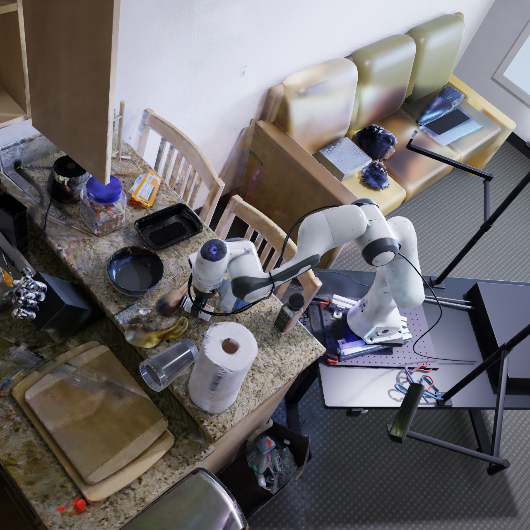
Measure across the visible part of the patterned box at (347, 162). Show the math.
Actual size ≈ 21.6 cm
Edges: (329, 145), (358, 172)
Size in pixels = √((358 − 329)² + (172 − 145)²) = 40 px
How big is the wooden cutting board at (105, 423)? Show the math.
Actual size ≈ 36.5 cm
Edges: (62, 364), (132, 459)
Size in pixels = √((132 − 62)² + (459 − 364)²) = 118 px
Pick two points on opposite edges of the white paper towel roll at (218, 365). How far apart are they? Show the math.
Actual size ≈ 14.6 cm
Edges: (196, 359), (246, 374)
Size in pixels = √((246 − 196)² + (374 − 359)²) = 52 px
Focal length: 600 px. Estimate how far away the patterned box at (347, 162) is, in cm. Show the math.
Depth = focal length × actual size ÷ size in pixels = 600 × 21.6 ÷ 40 = 324.0 cm
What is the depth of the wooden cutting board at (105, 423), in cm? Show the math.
Depth = focal length × actual size ÷ size in pixels = 600 × 36.5 ÷ 118 = 185.6 cm
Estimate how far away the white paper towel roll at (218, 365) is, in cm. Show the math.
Depth = focal length × actual size ÷ size in pixels = 600 × 14.6 ÷ 52 = 168.5 cm
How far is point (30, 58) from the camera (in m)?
1.432
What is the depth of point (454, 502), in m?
2.800
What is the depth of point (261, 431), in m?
2.312
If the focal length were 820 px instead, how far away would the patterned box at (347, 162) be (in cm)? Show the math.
Depth = focal length × actual size ÷ size in pixels = 820 × 21.6 ÷ 40 = 442.8 cm
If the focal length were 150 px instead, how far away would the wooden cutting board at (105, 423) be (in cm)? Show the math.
Depth = focal length × actual size ÷ size in pixels = 150 × 36.5 ÷ 118 = 46.4 cm
